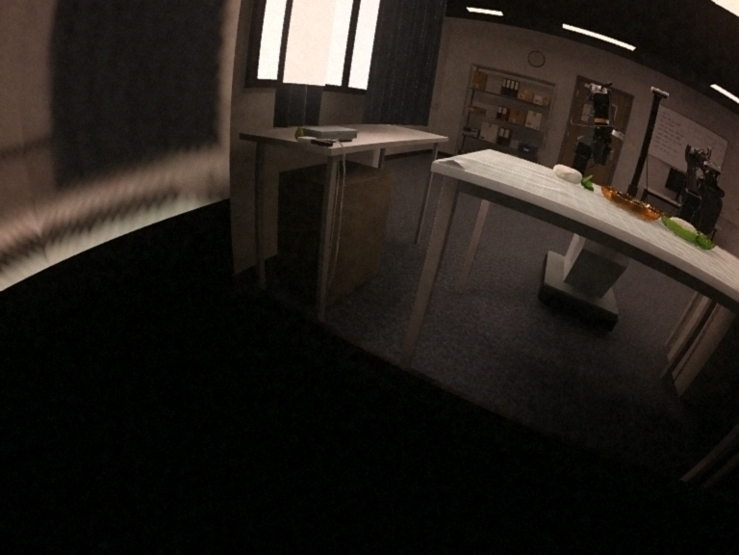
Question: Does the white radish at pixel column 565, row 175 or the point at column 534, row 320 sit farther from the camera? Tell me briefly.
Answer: The point at column 534, row 320 is further.

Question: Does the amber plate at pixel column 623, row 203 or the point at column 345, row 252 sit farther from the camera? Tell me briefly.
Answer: The point at column 345, row 252 is further.

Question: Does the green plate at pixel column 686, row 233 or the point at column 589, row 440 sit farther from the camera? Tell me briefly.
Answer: The point at column 589, row 440 is further.

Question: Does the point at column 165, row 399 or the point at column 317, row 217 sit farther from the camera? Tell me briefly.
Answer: The point at column 317, row 217 is further.

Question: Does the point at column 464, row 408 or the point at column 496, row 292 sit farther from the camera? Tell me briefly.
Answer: The point at column 496, row 292 is further.

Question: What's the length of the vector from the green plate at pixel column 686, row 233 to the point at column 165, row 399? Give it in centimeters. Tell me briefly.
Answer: roughly 176.5 cm

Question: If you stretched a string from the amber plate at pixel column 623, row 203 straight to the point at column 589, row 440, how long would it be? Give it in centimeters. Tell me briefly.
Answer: My estimate is 84.6 cm.

